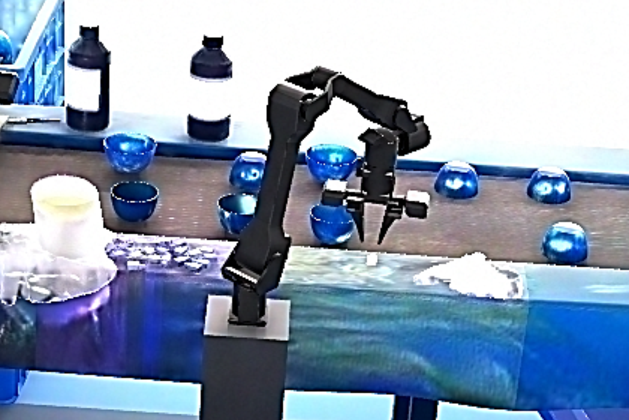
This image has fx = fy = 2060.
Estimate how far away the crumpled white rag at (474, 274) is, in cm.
374.5
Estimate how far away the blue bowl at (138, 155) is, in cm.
386.2
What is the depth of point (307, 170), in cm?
406.5
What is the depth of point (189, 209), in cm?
387.2
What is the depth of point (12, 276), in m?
3.561
